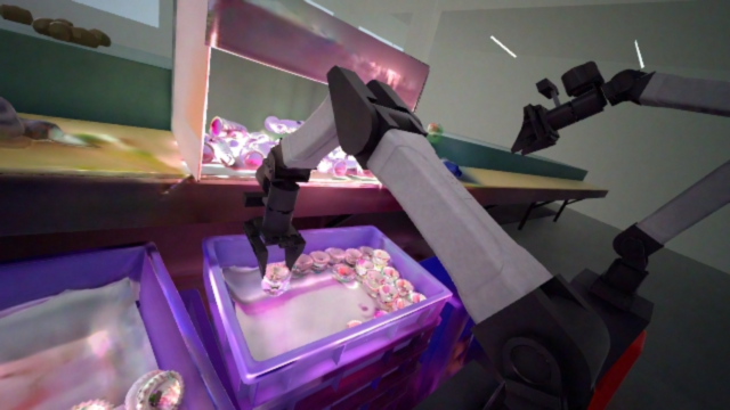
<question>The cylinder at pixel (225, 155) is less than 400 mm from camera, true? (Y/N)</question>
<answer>N</answer>
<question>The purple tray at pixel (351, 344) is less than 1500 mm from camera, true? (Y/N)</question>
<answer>Y</answer>
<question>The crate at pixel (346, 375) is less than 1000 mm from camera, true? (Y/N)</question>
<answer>Y</answer>
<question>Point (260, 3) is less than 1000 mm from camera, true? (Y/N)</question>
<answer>Y</answer>
